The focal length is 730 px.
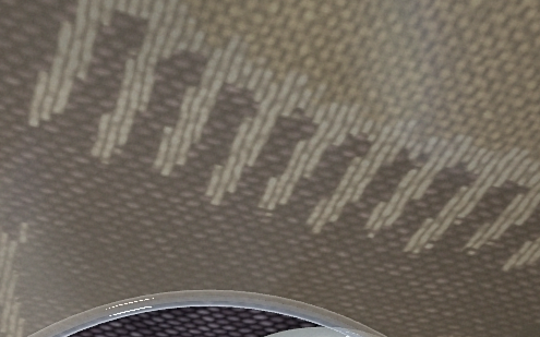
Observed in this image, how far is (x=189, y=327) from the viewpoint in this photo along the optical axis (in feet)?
0.588

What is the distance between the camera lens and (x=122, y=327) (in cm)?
17.9

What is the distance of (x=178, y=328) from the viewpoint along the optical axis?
0.179 metres

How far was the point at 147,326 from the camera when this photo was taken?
179 millimetres

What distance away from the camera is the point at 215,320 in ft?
0.582

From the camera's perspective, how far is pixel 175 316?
0.176 metres
